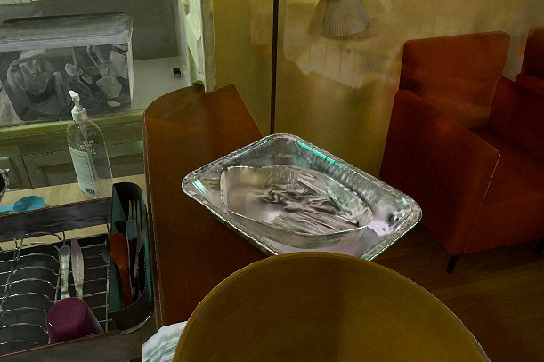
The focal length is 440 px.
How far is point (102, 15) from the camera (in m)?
1.524
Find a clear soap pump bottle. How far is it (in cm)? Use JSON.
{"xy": [90, 167], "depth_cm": 98.9}
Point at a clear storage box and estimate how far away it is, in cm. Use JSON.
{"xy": [91, 73], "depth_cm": 135.7}
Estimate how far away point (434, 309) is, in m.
0.425
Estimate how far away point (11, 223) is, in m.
0.841
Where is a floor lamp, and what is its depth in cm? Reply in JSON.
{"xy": [343, 15], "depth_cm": 172.0}
